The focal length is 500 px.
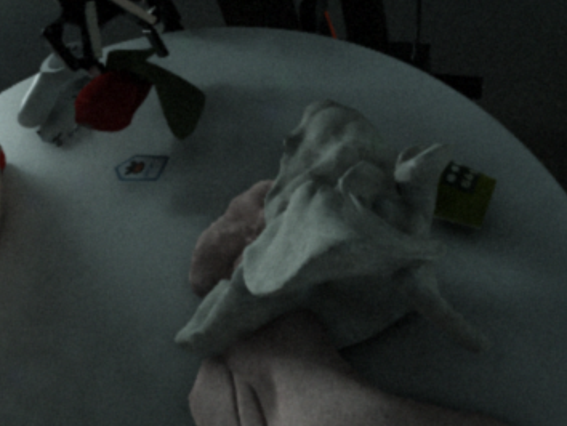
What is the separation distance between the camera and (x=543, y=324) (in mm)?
286

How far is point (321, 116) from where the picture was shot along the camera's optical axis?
329 millimetres

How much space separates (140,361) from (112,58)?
273mm

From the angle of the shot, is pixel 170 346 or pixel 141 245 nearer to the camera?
pixel 170 346

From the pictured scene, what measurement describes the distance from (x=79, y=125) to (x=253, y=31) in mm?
257

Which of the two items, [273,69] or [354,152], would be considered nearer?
[354,152]

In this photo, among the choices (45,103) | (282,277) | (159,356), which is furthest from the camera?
(45,103)

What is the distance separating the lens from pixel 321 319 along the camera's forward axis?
30.2 cm

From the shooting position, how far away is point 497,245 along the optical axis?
331mm

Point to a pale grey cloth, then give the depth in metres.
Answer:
(356, 271), 0.219 metres

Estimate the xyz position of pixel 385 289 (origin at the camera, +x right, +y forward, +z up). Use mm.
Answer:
(60, 289, -45)

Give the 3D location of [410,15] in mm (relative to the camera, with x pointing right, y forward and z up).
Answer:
(514, 1865, 799)

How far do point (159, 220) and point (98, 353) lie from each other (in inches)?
5.01

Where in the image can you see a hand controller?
(42, 92)

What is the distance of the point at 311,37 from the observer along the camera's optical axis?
0.551m

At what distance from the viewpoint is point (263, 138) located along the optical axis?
0.457 m

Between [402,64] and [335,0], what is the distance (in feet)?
5.782

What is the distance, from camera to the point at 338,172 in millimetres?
294

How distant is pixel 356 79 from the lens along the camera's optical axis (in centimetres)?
48.3
